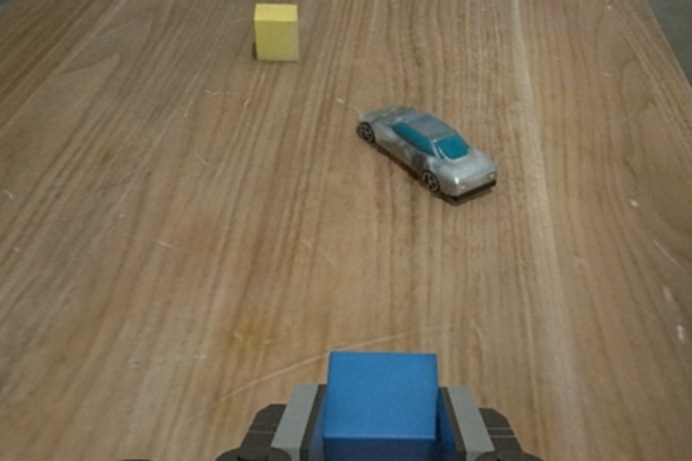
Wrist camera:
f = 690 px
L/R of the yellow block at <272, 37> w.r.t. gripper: Left
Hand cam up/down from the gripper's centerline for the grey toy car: Up
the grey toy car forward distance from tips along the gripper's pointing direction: 21.3 centimetres
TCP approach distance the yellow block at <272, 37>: 31.8 centimetres
